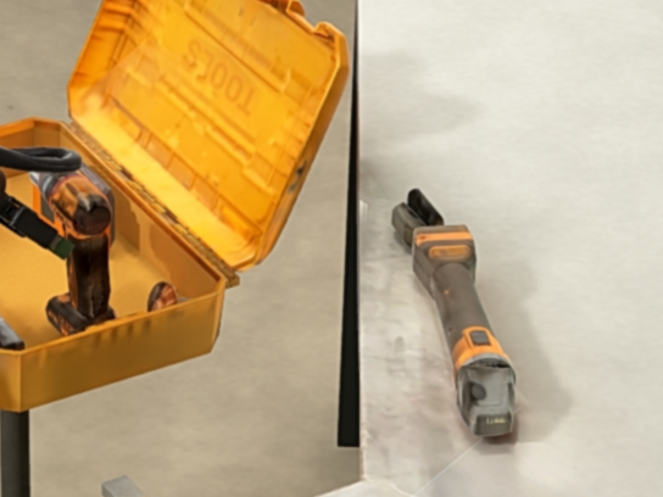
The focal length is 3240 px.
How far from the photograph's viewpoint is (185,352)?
158.41 inches

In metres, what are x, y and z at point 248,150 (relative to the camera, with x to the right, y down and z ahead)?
(-0.106, -0.124, 4.099)

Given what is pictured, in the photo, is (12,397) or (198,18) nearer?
(12,397)

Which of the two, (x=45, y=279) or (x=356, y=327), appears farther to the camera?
(x=356, y=327)

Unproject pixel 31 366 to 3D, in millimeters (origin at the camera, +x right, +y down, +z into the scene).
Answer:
(-361, 141, 3894)

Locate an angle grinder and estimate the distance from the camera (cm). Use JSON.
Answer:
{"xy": [486, 395], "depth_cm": 348.6}

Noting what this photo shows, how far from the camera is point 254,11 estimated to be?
4125mm

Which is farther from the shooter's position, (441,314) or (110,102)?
(110,102)

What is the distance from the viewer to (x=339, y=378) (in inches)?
204.91

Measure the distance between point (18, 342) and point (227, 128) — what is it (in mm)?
417

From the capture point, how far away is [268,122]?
13.368 feet

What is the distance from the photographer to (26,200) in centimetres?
431.9

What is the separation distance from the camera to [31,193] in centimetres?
433.5

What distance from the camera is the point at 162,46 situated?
4263 mm

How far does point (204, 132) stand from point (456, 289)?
0.650 meters

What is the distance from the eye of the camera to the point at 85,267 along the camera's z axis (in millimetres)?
3978

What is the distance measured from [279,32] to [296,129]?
136 millimetres

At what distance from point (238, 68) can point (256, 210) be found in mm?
194
